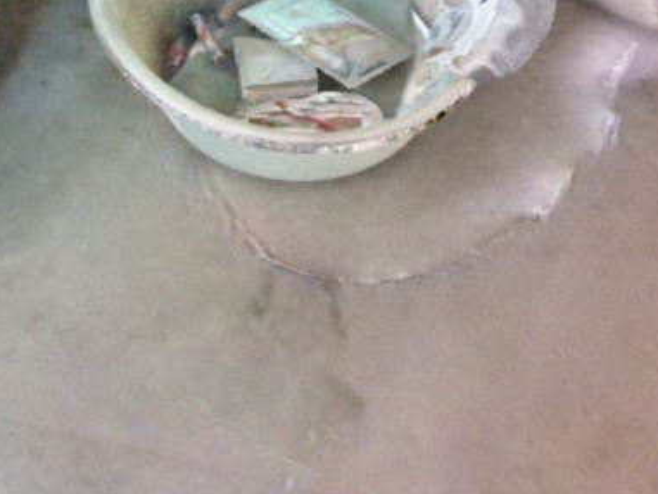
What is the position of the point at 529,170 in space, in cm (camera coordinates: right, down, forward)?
(13.6, -5.2, 95.6)

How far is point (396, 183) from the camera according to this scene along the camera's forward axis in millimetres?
945

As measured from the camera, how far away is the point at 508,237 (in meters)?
0.923

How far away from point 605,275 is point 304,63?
25.3 cm

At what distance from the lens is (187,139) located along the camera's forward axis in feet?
3.104

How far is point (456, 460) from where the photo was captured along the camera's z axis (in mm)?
829

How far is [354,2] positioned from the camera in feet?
3.398

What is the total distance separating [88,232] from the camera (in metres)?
0.912

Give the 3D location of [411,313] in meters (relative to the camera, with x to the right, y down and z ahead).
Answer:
(0.052, 0.042, 0.887)

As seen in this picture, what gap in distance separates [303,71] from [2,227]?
0.228 m

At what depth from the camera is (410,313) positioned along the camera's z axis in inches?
34.90

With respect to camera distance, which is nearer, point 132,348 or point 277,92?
point 132,348

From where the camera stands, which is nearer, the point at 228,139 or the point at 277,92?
the point at 228,139

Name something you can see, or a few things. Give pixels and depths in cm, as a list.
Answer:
- pale green packet (358, 59): 97.5 cm

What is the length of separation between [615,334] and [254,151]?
0.254 meters

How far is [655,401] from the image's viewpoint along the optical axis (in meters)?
0.857

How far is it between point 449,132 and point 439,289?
131 mm
